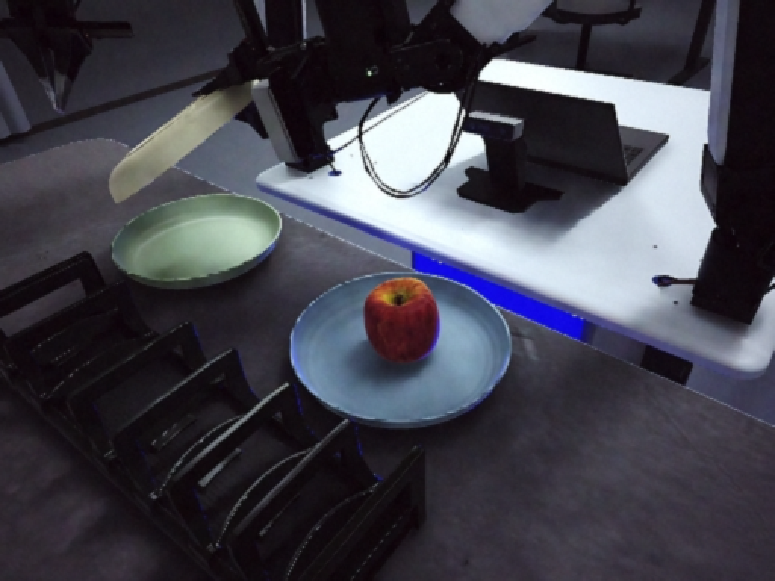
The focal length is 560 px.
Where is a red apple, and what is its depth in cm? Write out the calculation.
Pixel: (403, 339)
Endpoints: (401, 278), (401, 362)
Size in pixels = 362 - 278 = 84 px
Physical size ≈ 7.4 cm
Depth = focal length * physical size / size in pixels = 560 * 7.4 / 84 = 49.3 cm
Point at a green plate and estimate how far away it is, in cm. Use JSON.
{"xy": [191, 233], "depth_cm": 70.0}
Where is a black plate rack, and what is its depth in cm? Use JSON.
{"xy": [94, 391], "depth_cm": 39.6}
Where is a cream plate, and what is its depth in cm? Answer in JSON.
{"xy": [189, 123], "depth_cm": 50.2}
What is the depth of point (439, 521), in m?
0.38
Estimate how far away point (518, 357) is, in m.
0.51
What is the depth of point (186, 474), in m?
0.33
